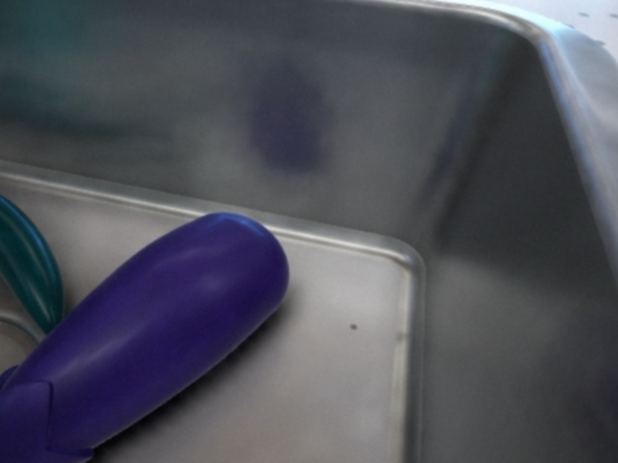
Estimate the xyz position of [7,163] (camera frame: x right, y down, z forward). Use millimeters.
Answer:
(-100, -23, 172)

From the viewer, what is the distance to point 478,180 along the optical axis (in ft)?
0.420

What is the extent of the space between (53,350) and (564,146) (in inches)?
3.78

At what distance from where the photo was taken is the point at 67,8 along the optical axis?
13.8cm

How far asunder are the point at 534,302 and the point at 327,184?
0.083 m

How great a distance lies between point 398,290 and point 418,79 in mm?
57

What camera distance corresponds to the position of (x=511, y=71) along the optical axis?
0.404ft

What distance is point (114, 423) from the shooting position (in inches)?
3.96

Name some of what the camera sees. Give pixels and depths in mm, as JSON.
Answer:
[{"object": "purple eggplant", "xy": [122, 322], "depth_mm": 102}]

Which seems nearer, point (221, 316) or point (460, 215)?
point (221, 316)

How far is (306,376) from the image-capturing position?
129mm

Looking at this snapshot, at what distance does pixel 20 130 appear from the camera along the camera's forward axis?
0.163 m

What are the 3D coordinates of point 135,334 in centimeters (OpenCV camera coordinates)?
(-3.3, 2.0, 10.1)

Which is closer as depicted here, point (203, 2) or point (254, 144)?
point (203, 2)

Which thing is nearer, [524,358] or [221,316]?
[524,358]

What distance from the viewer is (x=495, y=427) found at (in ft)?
0.271

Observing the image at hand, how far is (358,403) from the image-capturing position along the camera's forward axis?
0.125 m

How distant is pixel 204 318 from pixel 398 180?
70 millimetres
